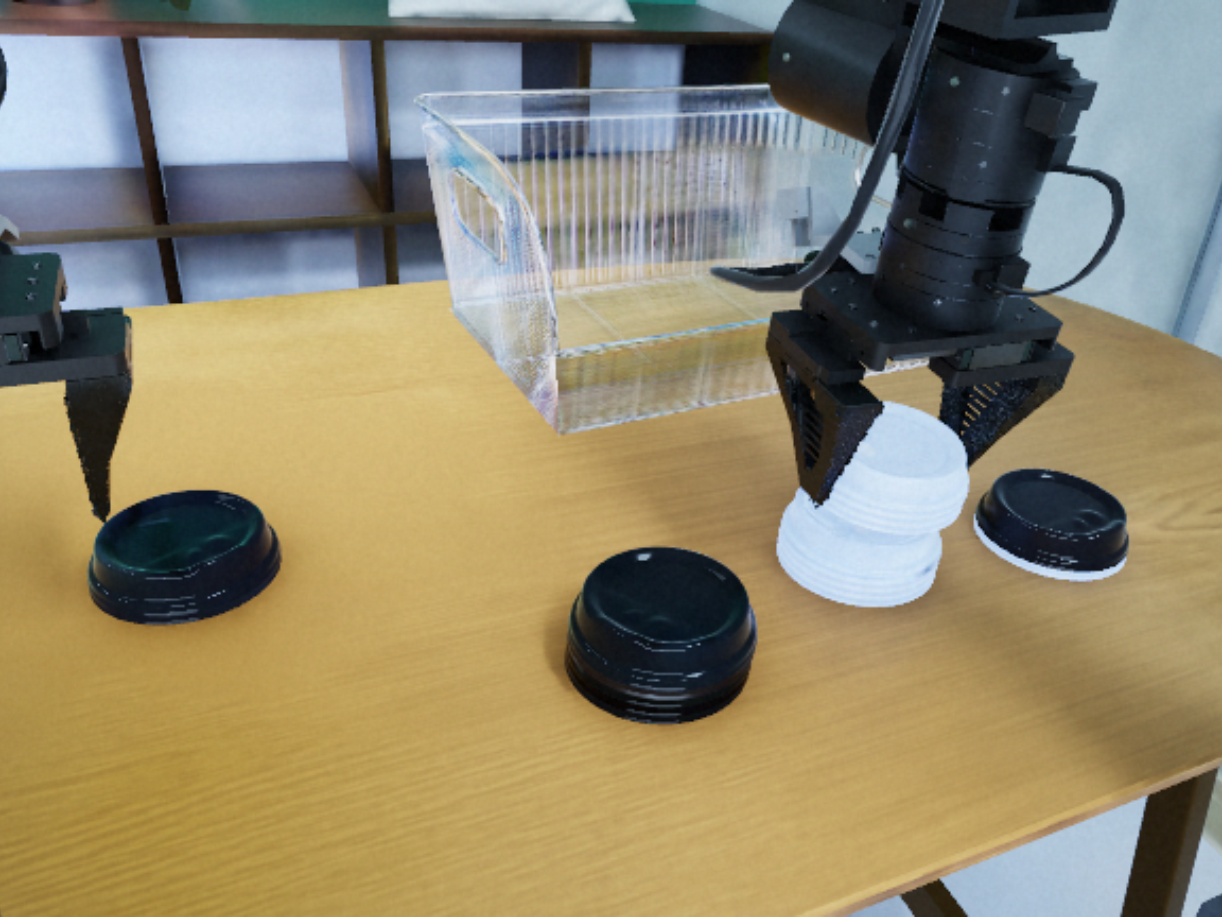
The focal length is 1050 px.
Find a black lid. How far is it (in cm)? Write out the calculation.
Position in the image: (1053, 538)
Opposite edges: (982, 495), (1128, 544)
Apparent size = √((1128 − 982)² + (544 − 495)²) = 154 px
Real size ≈ 7.9 cm
Depth = focal length × real size / apparent size = 1050 × 7.9 / 154 = 53.9 cm
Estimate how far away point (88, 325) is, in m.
0.381
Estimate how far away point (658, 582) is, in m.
0.459
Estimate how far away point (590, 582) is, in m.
0.449
